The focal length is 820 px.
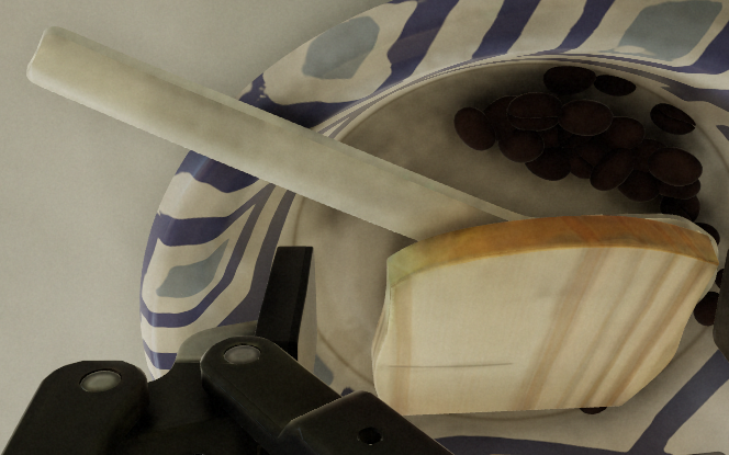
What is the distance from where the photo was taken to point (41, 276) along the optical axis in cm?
19.6

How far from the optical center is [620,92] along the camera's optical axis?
161 mm

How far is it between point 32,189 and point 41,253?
0.018m

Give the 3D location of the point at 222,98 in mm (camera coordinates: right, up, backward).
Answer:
(-21, 19, -122)

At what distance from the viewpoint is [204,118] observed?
0.122 m

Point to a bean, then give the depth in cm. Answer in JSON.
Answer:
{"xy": [470, 124], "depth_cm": 16.3}

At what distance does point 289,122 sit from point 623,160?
0.073 m

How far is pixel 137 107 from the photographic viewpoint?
11.9cm

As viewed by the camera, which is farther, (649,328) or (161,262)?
(649,328)

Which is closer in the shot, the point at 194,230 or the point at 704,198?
the point at 194,230

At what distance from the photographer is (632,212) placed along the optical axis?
0.180 meters

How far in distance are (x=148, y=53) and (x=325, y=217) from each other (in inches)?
2.00

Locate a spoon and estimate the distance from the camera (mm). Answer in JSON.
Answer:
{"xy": [250, 127], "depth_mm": 125}

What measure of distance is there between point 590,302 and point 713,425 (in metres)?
0.059

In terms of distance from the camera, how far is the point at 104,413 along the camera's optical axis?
0.340 ft

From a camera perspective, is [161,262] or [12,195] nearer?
[161,262]

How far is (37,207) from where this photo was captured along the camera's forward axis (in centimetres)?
18.6

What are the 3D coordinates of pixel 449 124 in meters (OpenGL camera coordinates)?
(0.018, 0.021, -0.170)

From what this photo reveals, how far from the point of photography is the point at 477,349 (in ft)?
0.558
